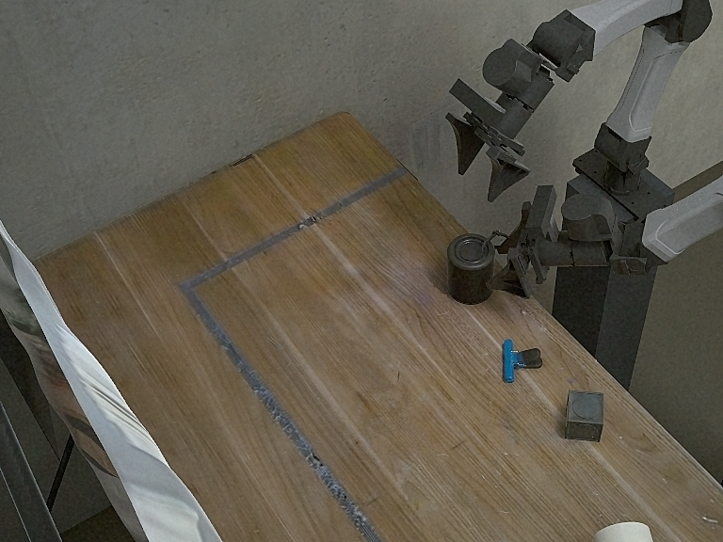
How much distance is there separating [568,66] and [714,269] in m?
1.552

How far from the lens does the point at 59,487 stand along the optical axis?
2376 mm

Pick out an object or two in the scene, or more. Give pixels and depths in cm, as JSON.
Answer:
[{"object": "black speaker", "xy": [468, 277], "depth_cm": 169.2}, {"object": "dark grey block", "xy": [585, 409], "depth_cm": 154.6}]

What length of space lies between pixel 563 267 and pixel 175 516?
1.550 metres

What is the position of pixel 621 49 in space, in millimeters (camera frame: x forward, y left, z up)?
(2479, -633, 539)

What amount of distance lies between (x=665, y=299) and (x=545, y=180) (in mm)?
494

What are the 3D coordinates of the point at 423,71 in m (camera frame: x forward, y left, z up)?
(2.152, -0.130, 0.421)

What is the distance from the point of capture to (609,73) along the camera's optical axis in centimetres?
251.5

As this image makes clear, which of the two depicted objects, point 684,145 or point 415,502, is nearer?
point 415,502

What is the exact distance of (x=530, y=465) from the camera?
155.4 cm

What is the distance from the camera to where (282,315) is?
1.770 metres

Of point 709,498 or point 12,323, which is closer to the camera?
point 12,323

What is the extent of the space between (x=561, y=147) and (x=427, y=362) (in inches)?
43.51

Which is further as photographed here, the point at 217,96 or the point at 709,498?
the point at 217,96

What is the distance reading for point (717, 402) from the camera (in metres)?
2.583

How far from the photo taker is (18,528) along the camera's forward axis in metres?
2.388

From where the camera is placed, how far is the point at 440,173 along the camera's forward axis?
7.880 feet

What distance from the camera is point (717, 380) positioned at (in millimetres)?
2623
